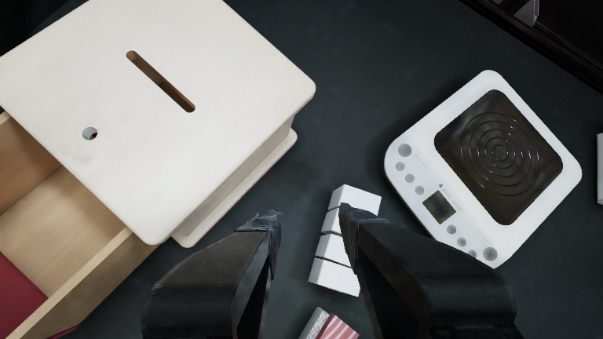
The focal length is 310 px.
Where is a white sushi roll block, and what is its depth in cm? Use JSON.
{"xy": [329, 275], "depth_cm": 26.0}
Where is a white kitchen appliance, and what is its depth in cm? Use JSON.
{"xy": [469, 191], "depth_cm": 30.6}
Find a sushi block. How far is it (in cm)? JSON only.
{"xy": [319, 314], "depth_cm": 27.0}
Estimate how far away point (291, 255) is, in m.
0.296
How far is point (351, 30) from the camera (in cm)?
37.2
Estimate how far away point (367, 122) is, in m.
0.345
